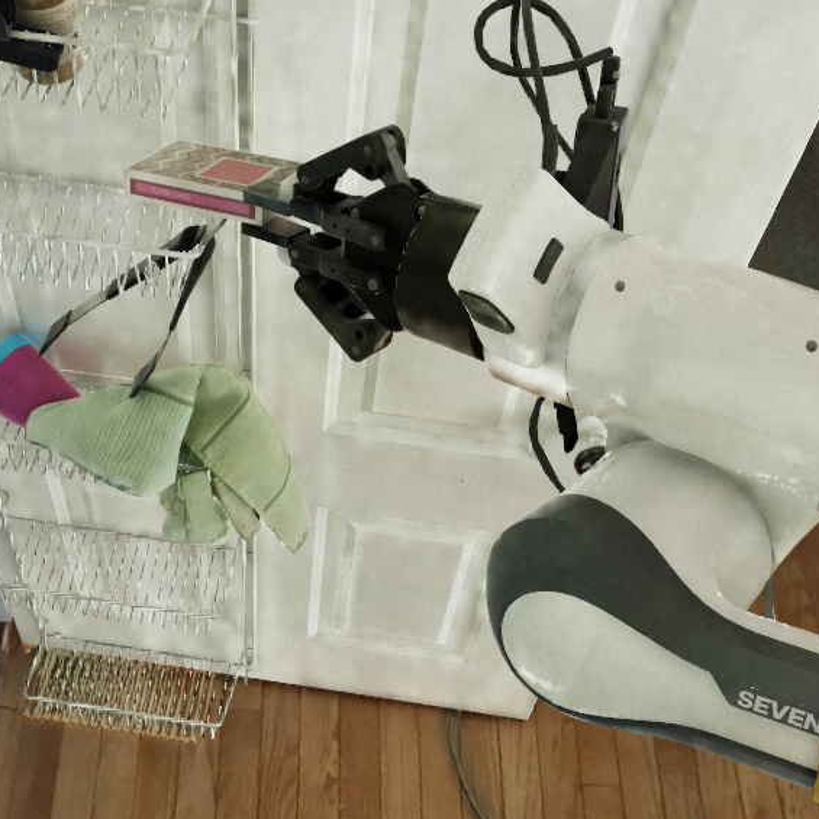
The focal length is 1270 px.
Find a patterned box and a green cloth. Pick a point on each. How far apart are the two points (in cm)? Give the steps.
Patterned box: pixel (203, 192), depth ~ 73.6 cm
Green cloth: pixel (223, 415), depth ~ 117.5 cm
Difference across the image ~ 15.3 cm
Depth difference = 117.5 - 73.6 = 43.9 cm
Distance = sqrt(difference across the image**2 + depth difference**2) = sqrt(15.3**2 + 43.9**2) = 46.5 cm
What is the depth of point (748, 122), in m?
0.911
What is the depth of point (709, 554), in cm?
54.3
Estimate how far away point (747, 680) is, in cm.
49.7
